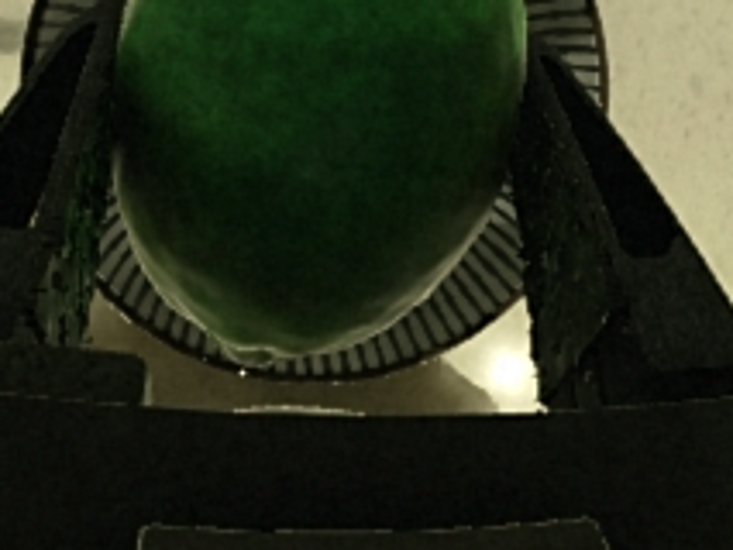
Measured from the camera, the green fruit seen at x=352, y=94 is 8 centimeters away.
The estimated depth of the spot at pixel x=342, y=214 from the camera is 9 centimeters.
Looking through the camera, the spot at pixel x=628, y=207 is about 9 centimeters away.
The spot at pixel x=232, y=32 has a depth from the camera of 8 centimeters.
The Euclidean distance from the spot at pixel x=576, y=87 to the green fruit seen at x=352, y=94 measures 4 centimeters.
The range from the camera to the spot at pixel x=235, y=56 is 8 centimeters.
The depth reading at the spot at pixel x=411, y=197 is 9 centimeters.
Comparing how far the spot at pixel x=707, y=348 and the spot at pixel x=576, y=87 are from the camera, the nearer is the spot at pixel x=707, y=348.
